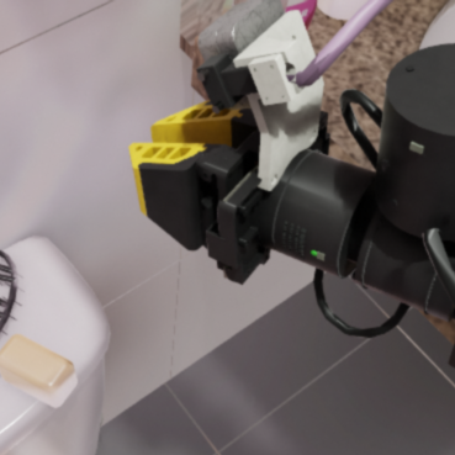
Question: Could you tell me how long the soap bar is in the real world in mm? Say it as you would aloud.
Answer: Seventy millimetres

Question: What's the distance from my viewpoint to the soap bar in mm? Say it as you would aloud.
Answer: Five hundred sixty-two millimetres

